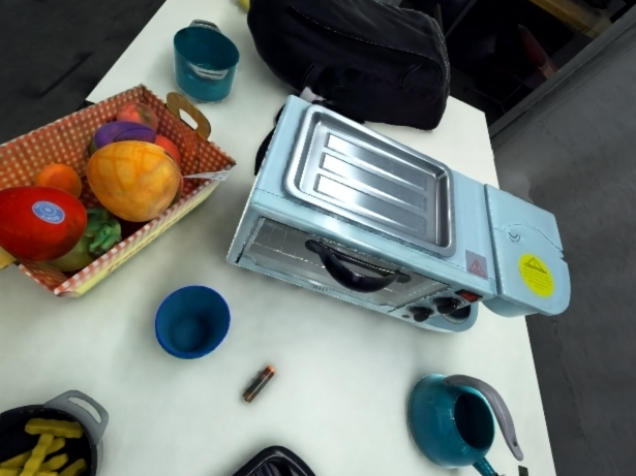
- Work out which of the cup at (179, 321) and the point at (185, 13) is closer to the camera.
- The cup at (179, 321) is closer to the camera.
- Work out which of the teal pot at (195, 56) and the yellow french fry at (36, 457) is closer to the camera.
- The yellow french fry is closer to the camera.
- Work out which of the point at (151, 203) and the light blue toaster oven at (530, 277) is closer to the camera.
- The point at (151, 203) is closer to the camera.
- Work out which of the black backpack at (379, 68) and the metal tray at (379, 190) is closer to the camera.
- The metal tray is closer to the camera.
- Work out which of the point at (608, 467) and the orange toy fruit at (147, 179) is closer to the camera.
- The orange toy fruit at (147, 179) is closer to the camera.
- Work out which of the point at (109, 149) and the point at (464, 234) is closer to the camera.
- The point at (109, 149) is closer to the camera.
